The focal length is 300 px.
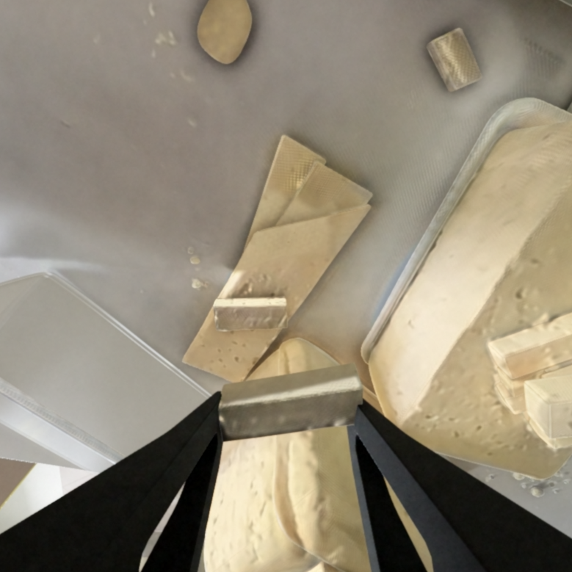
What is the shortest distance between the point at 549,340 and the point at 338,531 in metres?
0.12

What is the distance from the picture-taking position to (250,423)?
99 mm

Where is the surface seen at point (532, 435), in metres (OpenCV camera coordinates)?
(0.135, 0.083, 0.156)

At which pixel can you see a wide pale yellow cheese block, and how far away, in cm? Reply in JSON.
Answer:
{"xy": [534, 192], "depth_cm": 12.7}

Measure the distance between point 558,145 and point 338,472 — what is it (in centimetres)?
17.3

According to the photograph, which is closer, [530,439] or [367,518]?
[367,518]

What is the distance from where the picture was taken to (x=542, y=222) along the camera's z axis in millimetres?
118

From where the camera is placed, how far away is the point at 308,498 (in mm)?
120

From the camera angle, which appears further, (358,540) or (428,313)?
(428,313)

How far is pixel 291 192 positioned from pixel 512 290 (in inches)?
5.03

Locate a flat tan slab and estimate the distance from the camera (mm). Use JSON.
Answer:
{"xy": [302, 197], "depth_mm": 185}

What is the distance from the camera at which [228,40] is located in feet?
0.49

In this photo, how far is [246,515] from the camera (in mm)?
130

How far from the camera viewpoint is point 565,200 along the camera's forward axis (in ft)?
0.38

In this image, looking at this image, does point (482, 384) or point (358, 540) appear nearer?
point (358, 540)

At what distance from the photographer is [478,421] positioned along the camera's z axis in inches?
6.12

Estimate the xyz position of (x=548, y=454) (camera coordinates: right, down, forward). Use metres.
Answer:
(0.151, 0.098, 0.162)

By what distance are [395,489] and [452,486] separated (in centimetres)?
1.5

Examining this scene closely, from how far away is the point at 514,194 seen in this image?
13.9cm
